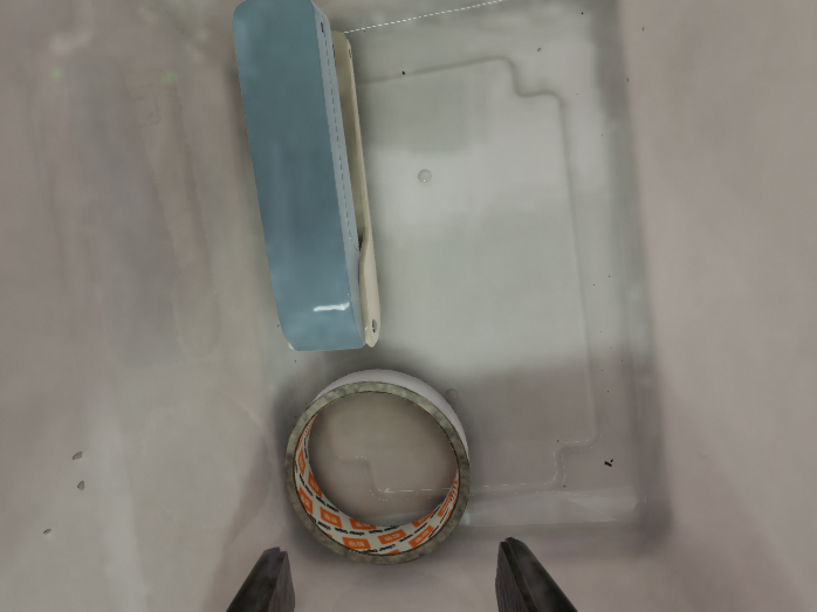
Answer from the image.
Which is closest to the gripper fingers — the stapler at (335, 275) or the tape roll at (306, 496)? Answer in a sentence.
Of the two candidates, the stapler at (335, 275) and the tape roll at (306, 496), the one nearest the TCP is the stapler.
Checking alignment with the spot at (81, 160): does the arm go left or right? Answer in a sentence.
To grasp the spot at (81, 160), the jaws have to slide left.
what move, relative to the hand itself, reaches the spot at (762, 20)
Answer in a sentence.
Seen from the gripper's frame, the fingertips reach the spot at (762, 20) by moving 10.3 centimeters to the right, 10.0 centimeters up and 8.7 centimeters forward.
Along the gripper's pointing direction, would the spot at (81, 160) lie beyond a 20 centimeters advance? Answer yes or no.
no
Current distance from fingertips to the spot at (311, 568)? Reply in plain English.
Straight-line range from the fingertips to the spot at (311, 568): 19.2 centimeters.
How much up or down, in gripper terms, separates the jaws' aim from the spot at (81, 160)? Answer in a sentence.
In the gripper's frame, the spot at (81, 160) sits relative to its pointing line, up or down, at 6.1 centimeters up.
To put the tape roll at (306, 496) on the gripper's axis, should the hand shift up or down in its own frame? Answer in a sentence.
In the gripper's frame, the vertical direction toward the tape roll at (306, 496) is down.
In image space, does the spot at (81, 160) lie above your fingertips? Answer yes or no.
Yes.
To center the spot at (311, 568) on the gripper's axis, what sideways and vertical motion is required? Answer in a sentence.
The sideways and vertical offset from the gripper's axis to the spot at (311, 568) is 3.6 centimeters to the left and 15.1 centimeters down.
